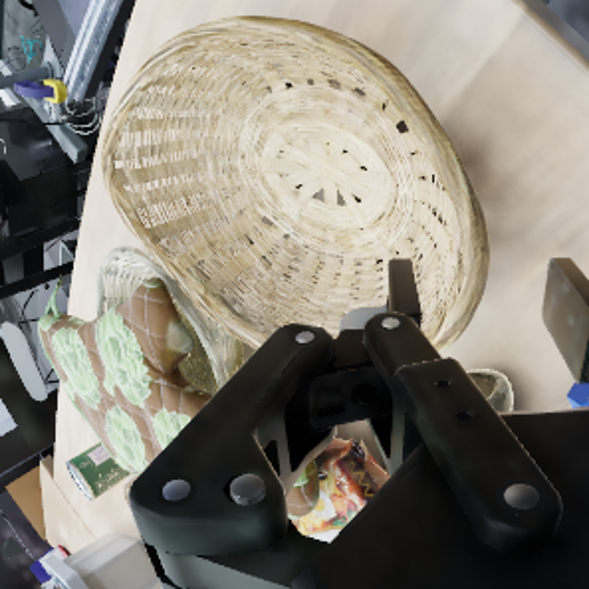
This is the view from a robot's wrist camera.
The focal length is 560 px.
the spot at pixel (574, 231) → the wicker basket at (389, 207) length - 9.2 cm
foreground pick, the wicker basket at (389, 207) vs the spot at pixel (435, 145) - The spot at pixel (435, 145)
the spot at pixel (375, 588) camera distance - 6.4 cm
